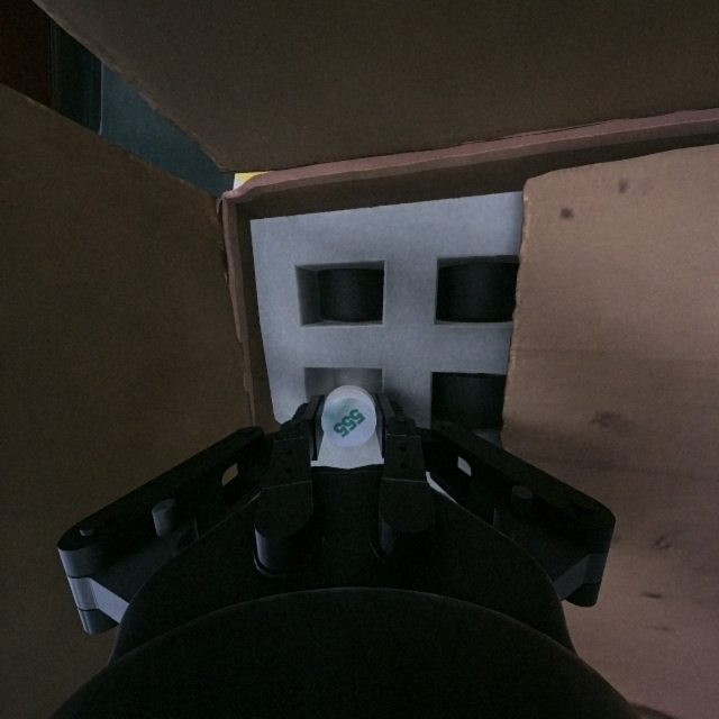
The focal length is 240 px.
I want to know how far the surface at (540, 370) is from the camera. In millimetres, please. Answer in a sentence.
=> Relative to the camera, the surface at (540, 370) sits at a depth of 125 mm.
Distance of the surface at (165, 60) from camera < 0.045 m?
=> No.
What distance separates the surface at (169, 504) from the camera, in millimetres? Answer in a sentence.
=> The surface at (169, 504) lies at roughly 65 mm from the camera.
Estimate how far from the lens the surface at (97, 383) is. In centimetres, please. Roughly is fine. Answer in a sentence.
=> Measured from the camera, the surface at (97, 383) is 9 cm away.
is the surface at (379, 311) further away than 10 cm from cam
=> Yes.
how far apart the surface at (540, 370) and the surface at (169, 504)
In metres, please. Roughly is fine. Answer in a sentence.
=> From the surface at (540, 370) to the surface at (169, 504) it is 0.16 m.
